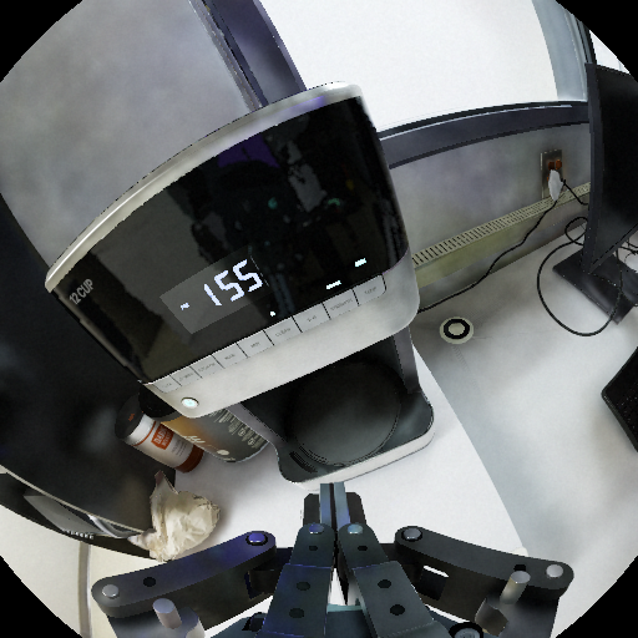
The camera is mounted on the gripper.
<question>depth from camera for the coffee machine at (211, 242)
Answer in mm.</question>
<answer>103mm.</answer>
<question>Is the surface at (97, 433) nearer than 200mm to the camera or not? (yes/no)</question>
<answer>No.</answer>
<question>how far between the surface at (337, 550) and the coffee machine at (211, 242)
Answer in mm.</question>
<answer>129mm.</answer>
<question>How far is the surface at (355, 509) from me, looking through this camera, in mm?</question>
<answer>93mm.</answer>
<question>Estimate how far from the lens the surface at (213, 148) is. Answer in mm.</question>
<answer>82mm.</answer>
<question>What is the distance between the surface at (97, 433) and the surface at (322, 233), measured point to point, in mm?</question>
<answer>451mm.</answer>
